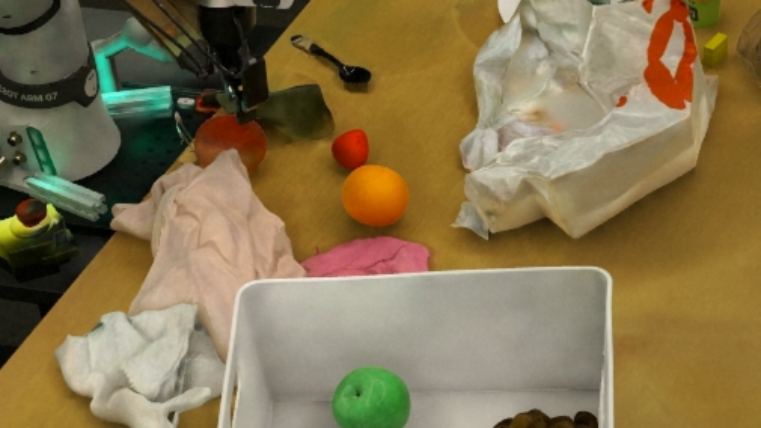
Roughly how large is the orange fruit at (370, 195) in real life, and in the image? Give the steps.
Actual span ≈ 7.4 cm
Edge pixels: (342, 195), (408, 195)
Span in the image = 408 − 342 = 66 px
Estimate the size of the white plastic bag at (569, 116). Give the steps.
Actual span ≈ 27.5 cm
Edge pixels: (478, 106), (706, 132)
Span in the image = √((706 − 478)² + (132 − 106)²) = 229 px
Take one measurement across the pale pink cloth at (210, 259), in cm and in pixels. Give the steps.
Actual span ≈ 20.0 cm
Edge pixels: (128, 310), (278, 217)
Span in the image = √((278 − 128)² + (310 − 217)²) = 176 px
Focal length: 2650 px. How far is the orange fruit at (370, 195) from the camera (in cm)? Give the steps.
Depth = focal length × actual span / span in the image = 2650 × 7.4 / 66 = 297.1 cm
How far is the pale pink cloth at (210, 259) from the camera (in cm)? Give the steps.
Depth = focal length × actual span / span in the image = 2650 × 20.0 / 176 = 301.1 cm
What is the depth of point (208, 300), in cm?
284.5
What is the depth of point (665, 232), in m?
2.925
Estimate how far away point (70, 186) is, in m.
3.205
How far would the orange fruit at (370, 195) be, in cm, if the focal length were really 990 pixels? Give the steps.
Depth = focal length × actual span / span in the image = 990 × 7.4 / 66 = 111.0 cm
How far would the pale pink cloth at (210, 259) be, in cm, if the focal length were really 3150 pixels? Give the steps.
Depth = focal length × actual span / span in the image = 3150 × 20.0 / 176 = 358.0 cm
